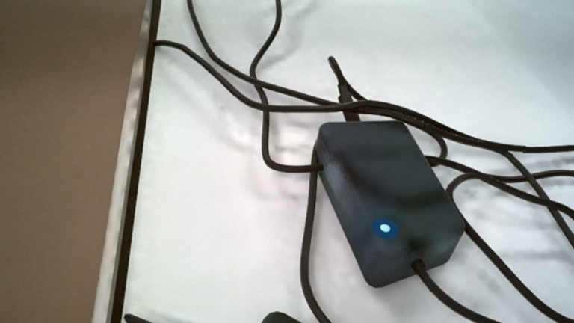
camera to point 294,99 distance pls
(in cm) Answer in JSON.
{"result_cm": 36.8}
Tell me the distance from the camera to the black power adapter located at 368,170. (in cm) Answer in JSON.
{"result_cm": 28.0}
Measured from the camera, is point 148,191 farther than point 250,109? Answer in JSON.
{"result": false}
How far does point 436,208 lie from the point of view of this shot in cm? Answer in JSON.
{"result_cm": 26.5}
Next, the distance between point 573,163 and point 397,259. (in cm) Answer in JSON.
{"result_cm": 17.6}
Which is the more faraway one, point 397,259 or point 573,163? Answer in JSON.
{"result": "point 573,163"}
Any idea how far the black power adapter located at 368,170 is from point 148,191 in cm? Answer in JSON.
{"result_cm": 11.6}
